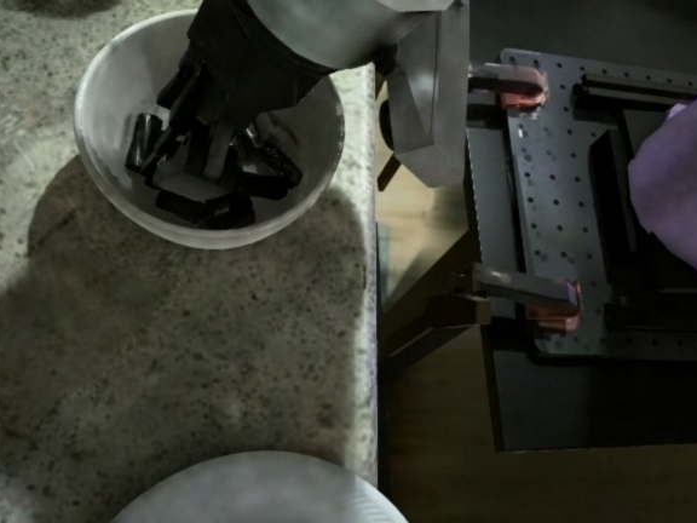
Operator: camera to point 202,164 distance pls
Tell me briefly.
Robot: About 13.1 inches.
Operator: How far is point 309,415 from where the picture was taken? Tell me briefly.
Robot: Estimated at 16.6 inches.
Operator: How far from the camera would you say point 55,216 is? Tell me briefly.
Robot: Close to 17.0 inches.
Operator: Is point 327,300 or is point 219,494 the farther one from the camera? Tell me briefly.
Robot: Point 327,300 is further away.
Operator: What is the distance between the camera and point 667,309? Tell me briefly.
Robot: I'd say 21.5 inches.
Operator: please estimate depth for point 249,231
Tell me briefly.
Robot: It's 14.5 inches away.
